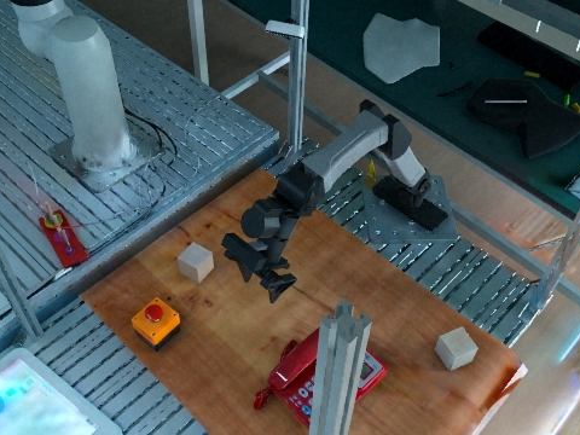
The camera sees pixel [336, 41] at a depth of 2.2 m.
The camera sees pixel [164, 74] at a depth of 2.0 m.
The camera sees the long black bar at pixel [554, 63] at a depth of 2.1 m.
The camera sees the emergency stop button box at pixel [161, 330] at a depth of 1.4 m.
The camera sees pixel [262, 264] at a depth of 1.2 m.
